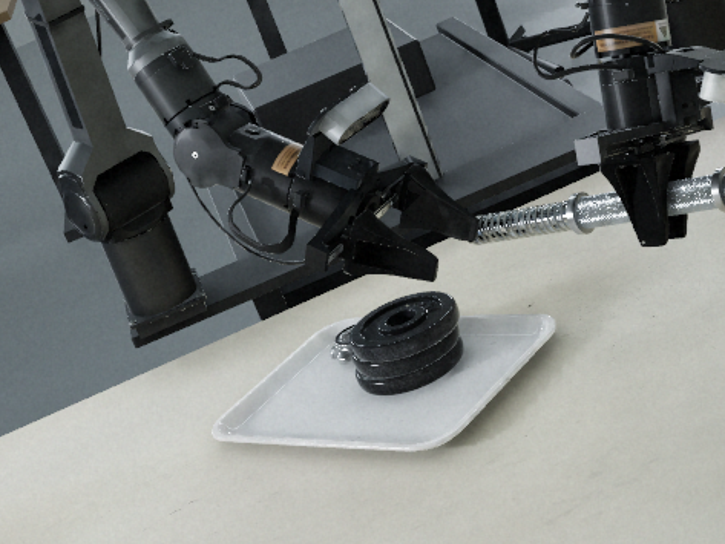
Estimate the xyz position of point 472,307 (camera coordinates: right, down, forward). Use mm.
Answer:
(98, 31, 1416)

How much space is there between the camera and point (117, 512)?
4.272 ft

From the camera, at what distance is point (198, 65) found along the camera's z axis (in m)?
1.348

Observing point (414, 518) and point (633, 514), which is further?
point (414, 518)

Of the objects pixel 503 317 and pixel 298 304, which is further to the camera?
pixel 298 304

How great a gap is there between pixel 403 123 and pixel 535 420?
0.529 metres

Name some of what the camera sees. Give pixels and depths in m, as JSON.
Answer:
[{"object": "black weight plate", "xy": [393, 331], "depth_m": 1.303}, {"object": "white tray", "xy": [291, 394], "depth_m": 1.376}]

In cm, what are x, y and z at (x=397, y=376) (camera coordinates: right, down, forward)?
(2.9, 8.5, 129.4)

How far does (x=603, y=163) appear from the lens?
1205 millimetres

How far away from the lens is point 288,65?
2161 mm

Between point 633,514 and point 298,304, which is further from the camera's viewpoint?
point 298,304

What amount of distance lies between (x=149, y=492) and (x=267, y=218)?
0.571m

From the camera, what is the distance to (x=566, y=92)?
180.7cm

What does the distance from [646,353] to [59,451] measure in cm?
56.2

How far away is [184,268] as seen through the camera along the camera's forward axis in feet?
5.116

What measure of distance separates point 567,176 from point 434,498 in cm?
60.8

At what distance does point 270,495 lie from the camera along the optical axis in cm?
123.1

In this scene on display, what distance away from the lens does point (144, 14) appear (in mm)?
1350
